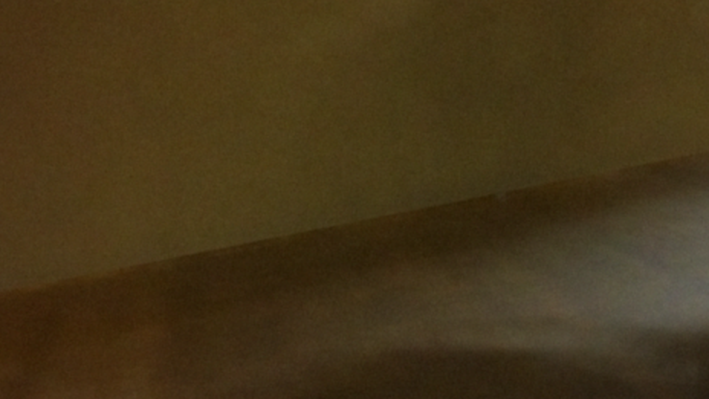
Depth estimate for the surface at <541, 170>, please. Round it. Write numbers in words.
Twenty-five inches.

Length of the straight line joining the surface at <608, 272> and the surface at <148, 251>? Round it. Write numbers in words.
Ten inches.

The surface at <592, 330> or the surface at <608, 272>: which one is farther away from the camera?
The surface at <608, 272>.

